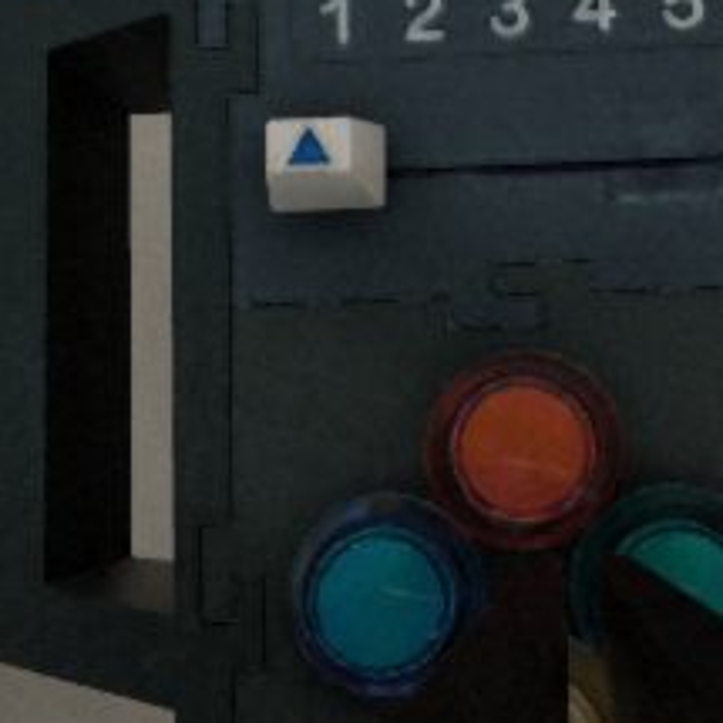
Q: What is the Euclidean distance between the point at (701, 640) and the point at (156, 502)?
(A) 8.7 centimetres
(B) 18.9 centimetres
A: B
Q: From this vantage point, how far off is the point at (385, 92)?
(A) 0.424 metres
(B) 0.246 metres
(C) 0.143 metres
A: C
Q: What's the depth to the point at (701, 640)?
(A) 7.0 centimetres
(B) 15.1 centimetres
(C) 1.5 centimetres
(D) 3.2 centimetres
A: A
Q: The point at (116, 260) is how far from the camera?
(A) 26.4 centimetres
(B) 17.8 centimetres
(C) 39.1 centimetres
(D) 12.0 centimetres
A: B
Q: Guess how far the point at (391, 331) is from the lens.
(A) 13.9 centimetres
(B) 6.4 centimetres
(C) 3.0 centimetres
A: A
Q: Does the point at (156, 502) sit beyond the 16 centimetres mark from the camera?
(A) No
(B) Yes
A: B
